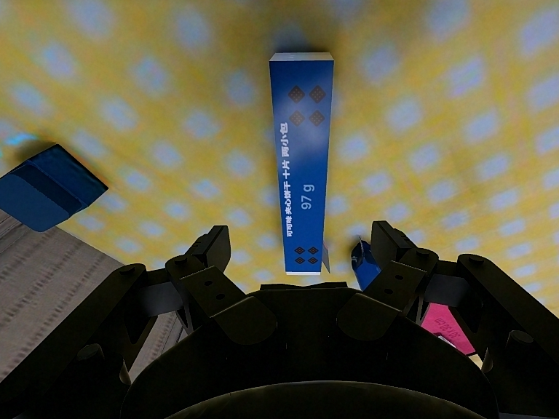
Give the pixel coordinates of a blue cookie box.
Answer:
[302,209]

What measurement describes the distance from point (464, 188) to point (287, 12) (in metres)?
0.262

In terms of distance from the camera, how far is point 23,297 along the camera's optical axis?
1.997ft

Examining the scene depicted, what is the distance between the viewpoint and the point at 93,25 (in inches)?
8.64

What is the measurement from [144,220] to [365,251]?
0.302 m

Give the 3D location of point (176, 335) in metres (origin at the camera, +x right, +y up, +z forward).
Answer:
(-0.298, -0.379, 0.775)

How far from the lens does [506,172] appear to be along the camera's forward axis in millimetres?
258

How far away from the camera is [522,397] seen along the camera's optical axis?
5.2cm

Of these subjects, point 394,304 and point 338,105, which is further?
point 338,105

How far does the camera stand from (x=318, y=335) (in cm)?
6.6

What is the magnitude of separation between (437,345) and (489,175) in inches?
11.56

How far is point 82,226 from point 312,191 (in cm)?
33.1

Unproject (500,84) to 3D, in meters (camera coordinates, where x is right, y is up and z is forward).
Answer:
(0.201, 0.112, 0.208)

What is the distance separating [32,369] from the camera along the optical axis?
0.209 feet

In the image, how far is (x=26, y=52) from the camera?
0.783 ft

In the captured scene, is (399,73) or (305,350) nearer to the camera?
(305,350)

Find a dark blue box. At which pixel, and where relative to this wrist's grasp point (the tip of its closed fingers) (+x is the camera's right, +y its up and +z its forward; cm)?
(70,187), offset (-23.2, 3.8, 13.2)

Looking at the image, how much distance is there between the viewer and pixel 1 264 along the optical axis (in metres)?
0.614

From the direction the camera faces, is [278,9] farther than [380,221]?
Yes
